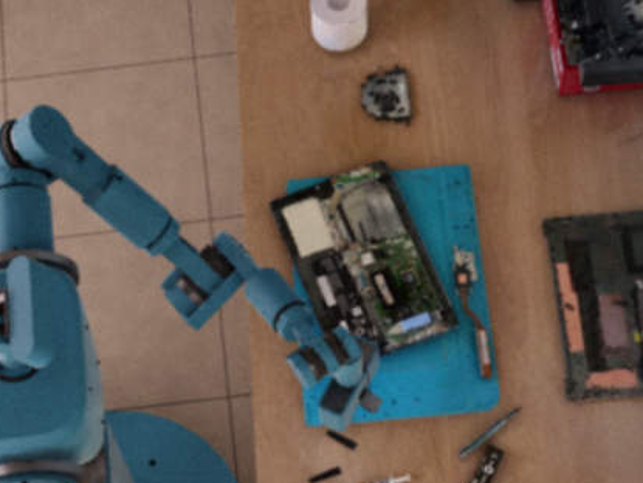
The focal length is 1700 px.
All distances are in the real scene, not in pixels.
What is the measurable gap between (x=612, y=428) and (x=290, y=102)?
34.57 inches

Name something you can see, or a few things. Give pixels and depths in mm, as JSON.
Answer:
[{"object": "black desktop motherboard", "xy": [618, 19], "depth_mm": 3175}, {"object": "white paper roll", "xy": [349, 31], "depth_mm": 3285}, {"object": "blue work mat", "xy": [429, 206], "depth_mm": 3192}]

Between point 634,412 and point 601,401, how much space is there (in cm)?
5.9

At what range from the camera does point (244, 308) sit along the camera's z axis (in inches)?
154.37

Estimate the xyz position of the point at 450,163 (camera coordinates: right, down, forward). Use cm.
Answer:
(24.3, -14.8, 323.2)

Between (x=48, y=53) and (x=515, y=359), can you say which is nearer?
(x=515, y=359)

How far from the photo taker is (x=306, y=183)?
10.566 ft

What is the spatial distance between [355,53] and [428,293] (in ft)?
1.764

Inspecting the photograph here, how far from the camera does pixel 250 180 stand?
3229mm

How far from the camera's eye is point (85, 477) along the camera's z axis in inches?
97.37

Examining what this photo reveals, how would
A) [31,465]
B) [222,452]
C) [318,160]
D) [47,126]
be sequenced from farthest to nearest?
[222,452], [318,160], [47,126], [31,465]

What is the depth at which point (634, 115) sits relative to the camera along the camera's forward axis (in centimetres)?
326.5

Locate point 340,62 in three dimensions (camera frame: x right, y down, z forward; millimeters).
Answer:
(36, -350, 3334)

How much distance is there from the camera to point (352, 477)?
297.4 centimetres

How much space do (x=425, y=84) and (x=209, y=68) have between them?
1.017 metres

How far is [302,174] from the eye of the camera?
10.602ft

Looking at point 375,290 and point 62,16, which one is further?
point 62,16

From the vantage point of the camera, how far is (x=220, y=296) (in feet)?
9.285
